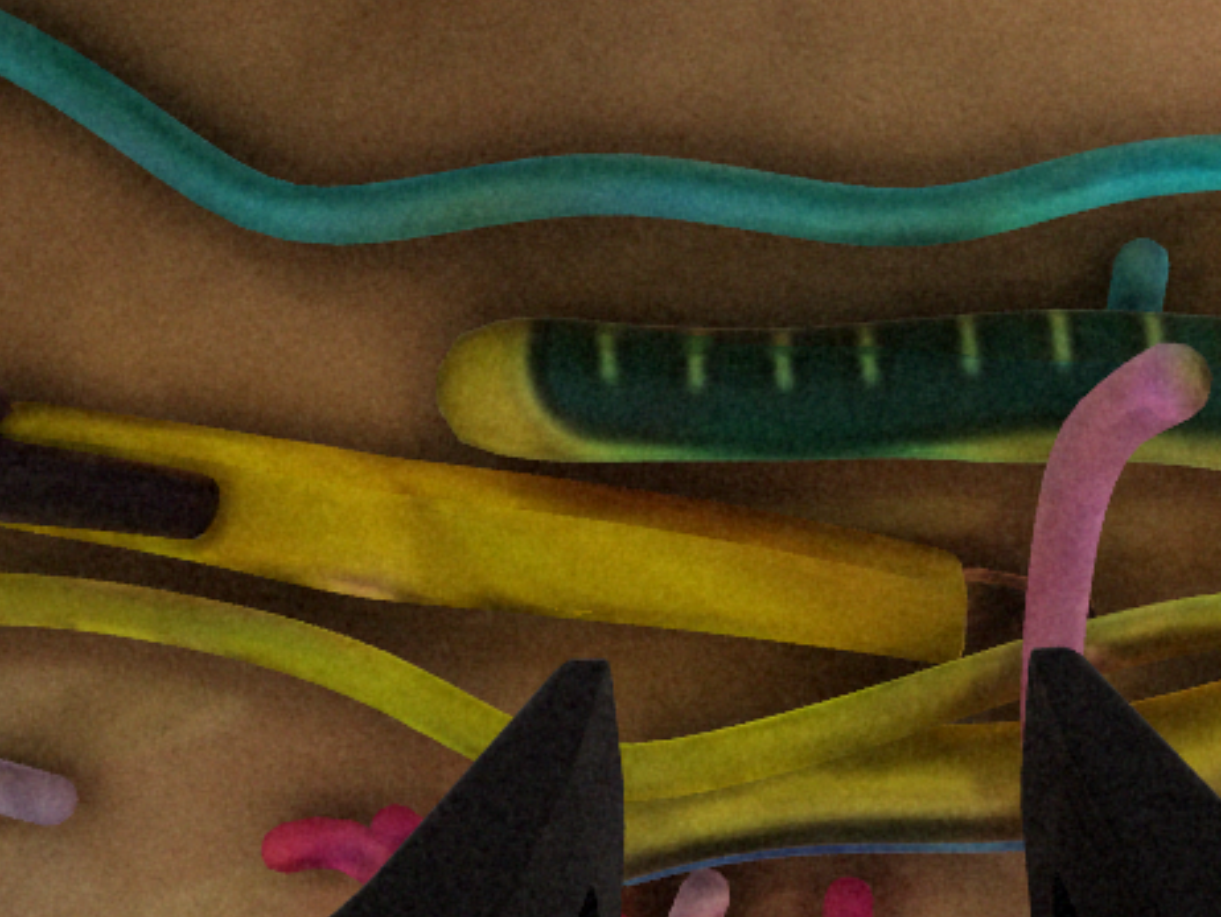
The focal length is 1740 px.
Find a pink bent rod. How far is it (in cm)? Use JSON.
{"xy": [1053, 582], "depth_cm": 17.8}
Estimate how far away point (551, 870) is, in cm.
9.0
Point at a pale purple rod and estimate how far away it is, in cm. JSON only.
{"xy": [11, 780], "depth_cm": 22.0}
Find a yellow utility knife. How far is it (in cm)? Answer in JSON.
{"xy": [339, 511], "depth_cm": 20.1}
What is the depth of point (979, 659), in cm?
20.5
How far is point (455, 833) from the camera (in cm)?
8.7
